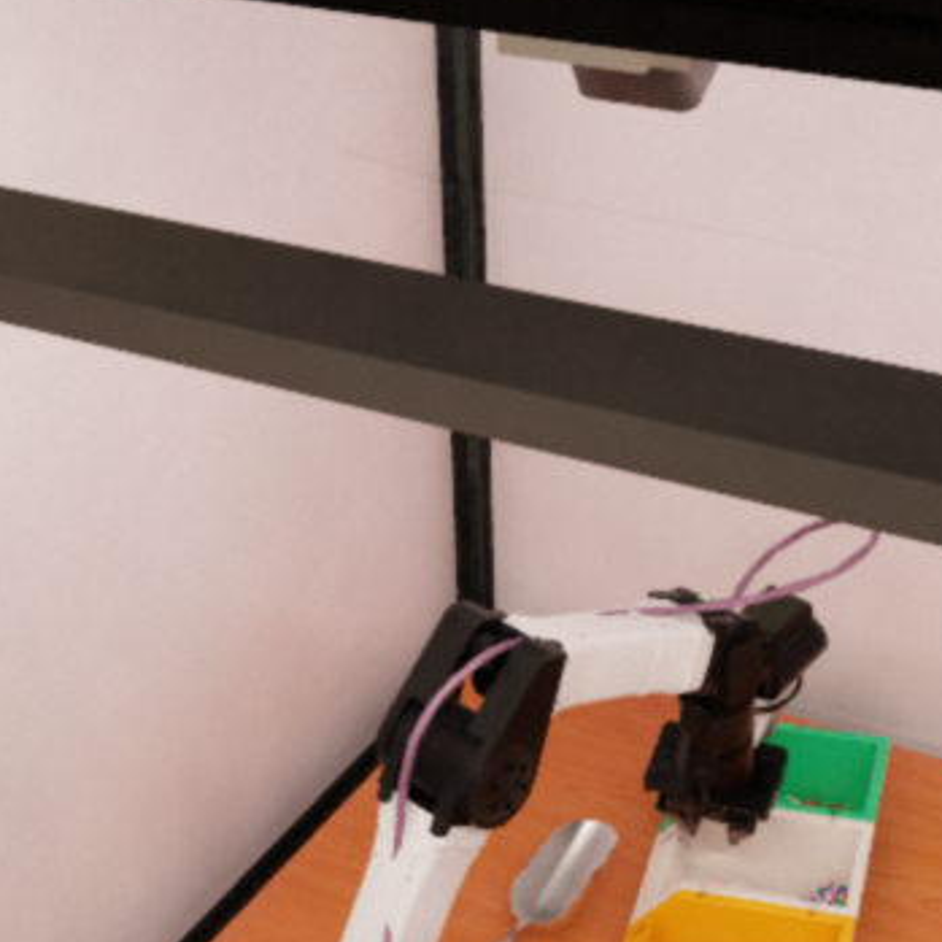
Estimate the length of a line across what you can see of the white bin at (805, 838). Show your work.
Physical size ≈ 18.6 cm
Edges: (647, 867), (869, 862)
Size in pixels = √((869 − 647)² + (867 − 862)²) = 222 px
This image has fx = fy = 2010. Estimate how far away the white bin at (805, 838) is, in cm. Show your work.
Depth = focal length × physical size ÷ size in pixels = 2010 × 18.6 ÷ 222 = 168.4 cm
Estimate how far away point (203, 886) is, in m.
1.81
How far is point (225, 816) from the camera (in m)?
1.81
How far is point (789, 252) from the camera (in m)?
1.72
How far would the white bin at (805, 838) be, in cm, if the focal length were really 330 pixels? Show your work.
Depth = focal length × physical size ÷ size in pixels = 330 × 18.6 ÷ 222 = 27.6 cm
